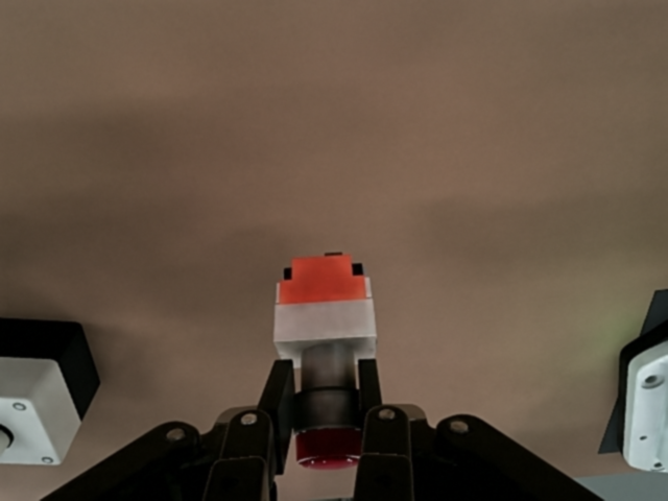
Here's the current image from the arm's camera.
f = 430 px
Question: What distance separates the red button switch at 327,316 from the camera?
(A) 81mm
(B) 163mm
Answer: (B) 163mm

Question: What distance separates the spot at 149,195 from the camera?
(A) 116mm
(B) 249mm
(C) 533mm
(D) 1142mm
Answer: (B) 249mm

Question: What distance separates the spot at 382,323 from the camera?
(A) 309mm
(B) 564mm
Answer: (A) 309mm

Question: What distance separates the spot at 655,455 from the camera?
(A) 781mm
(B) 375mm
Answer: (B) 375mm

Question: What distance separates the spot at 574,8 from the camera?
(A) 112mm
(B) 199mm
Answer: (B) 199mm

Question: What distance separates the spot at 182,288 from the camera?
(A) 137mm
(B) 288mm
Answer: (B) 288mm

